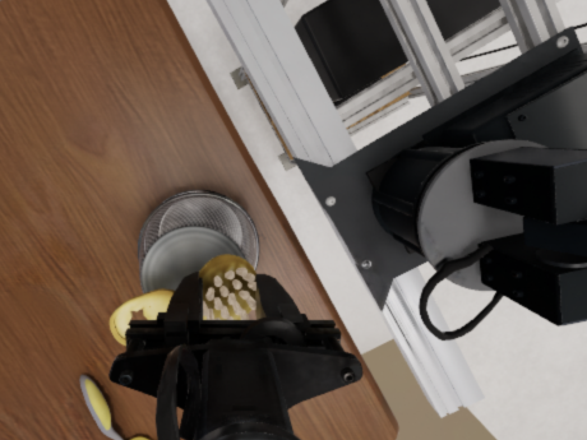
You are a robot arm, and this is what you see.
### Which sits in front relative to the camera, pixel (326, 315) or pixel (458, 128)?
pixel (458, 128)

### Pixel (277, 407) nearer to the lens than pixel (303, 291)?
Yep

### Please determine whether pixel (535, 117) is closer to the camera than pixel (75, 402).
Yep

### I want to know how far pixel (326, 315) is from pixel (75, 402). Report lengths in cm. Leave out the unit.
29.2

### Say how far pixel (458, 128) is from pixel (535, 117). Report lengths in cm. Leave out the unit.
4.3

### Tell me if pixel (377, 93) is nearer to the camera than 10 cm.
Nope

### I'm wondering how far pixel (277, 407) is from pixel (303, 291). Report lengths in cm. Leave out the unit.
23.3

